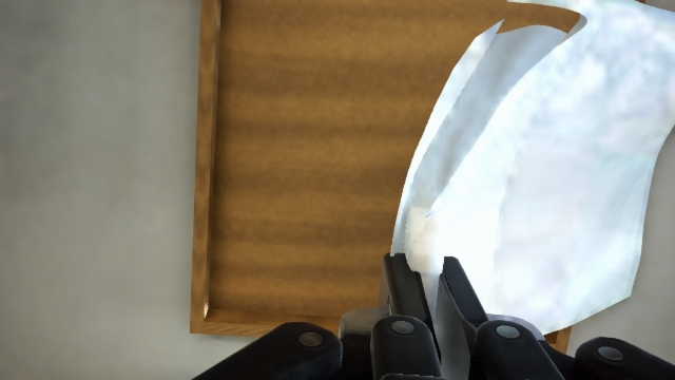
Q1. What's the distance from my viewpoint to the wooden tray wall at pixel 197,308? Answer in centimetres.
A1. 37.4 centimetres

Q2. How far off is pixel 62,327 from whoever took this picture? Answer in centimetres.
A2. 40.1 centimetres

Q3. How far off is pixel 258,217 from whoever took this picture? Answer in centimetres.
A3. 37.8 centimetres

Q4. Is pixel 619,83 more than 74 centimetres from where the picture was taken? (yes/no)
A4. no

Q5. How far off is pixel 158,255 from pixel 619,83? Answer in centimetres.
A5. 27.6 centimetres

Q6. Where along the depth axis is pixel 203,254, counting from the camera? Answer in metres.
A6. 0.365 metres

